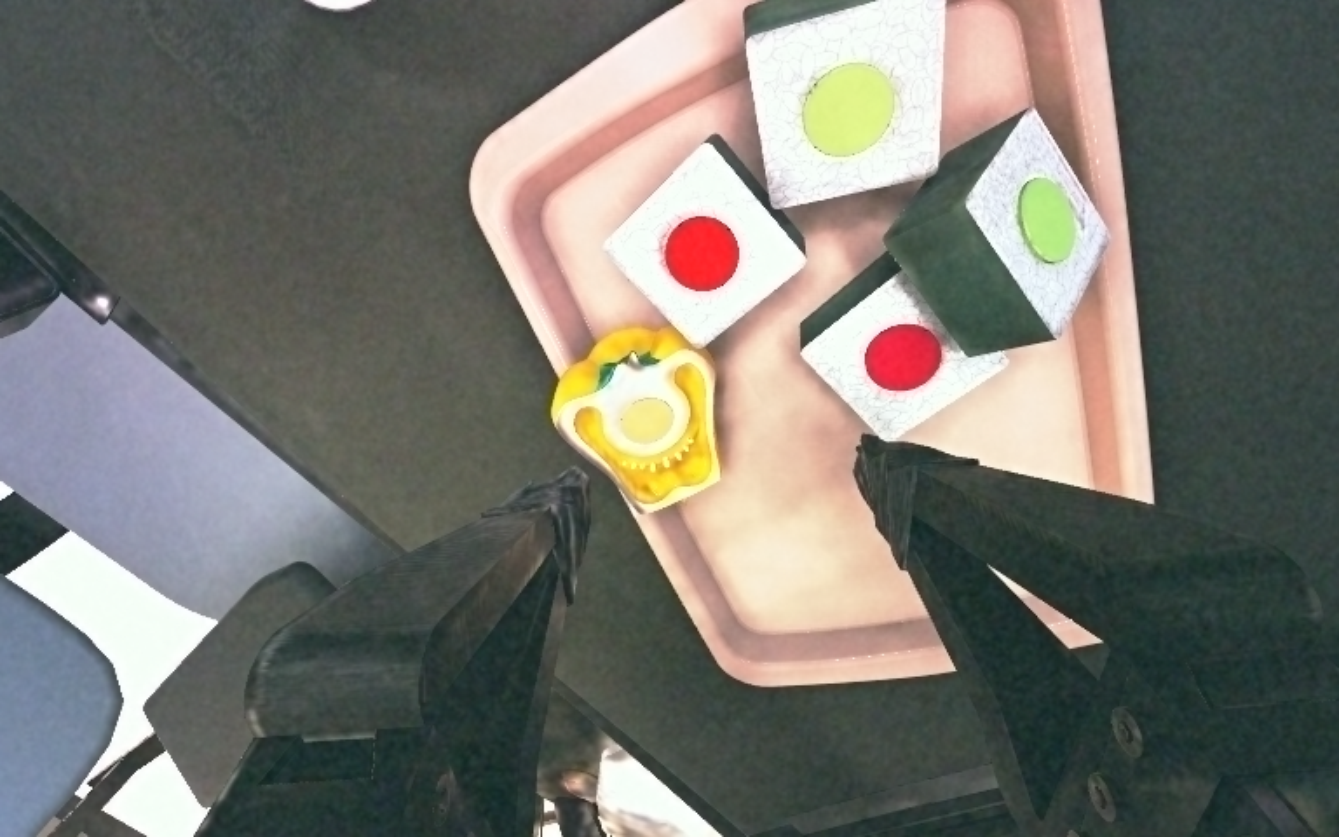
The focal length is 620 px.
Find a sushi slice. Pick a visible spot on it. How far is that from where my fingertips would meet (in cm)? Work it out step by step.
Where the fingertips would meet: pixel (721, 468), depth ≈ 14.5 cm
Sushi slice: pixel (985, 220), depth ≈ 12.2 cm
Forward = object depth - fingertip depth = 12.2 - 14.5 = -2.3 cm
Right of the fingertips ≈ 5.0 cm
Down from the fingertips ≈ -5.0 cm
Distance = √(forward² + right² + down²) = √((-2.3)² + 5.0² + (-5.0)²) = 7.4 cm
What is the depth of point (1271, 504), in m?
0.19
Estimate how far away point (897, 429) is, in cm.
16.8
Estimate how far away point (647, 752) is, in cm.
30.3
